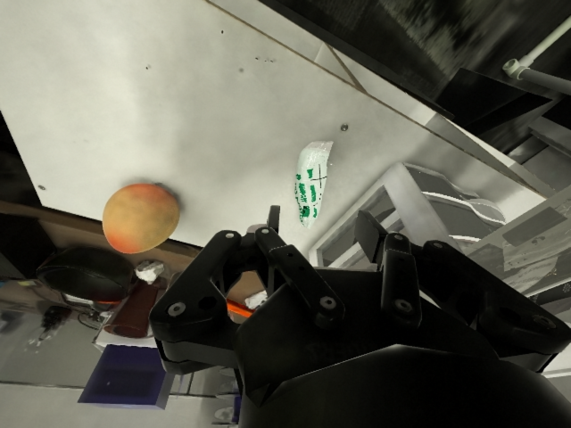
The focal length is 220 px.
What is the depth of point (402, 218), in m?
0.208
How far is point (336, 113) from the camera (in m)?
0.207
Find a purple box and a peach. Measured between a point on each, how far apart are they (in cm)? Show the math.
Purple box: at (141, 370), depth ≈ 51.2 cm
Peach: at (134, 205), depth ≈ 22.8 cm
Difference across the image ≈ 41.7 cm
Depth difference = 51.2 - 22.8 = 28.4 cm
Distance = √(difference across the image² + depth difference²) = √(41.7² + 28.4²) = 50.5 cm
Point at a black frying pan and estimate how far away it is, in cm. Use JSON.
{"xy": [102, 274], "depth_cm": 45.9}
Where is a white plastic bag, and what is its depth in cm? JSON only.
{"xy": [310, 185], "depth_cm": 23.9}
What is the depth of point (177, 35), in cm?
16.8
